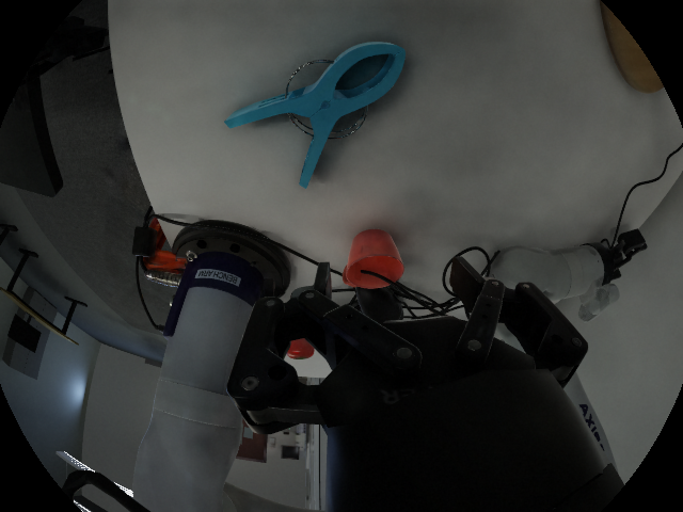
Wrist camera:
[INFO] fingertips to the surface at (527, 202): Right 17 cm, then up 4 cm, then forward 7 cm.
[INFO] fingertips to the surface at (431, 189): Right 5 cm, then up 5 cm, then forward 6 cm.
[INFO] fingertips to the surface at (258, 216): Left 12 cm, then up 2 cm, then forward 8 cm.
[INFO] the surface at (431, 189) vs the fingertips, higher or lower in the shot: Higher.
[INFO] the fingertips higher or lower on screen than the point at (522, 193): Lower.
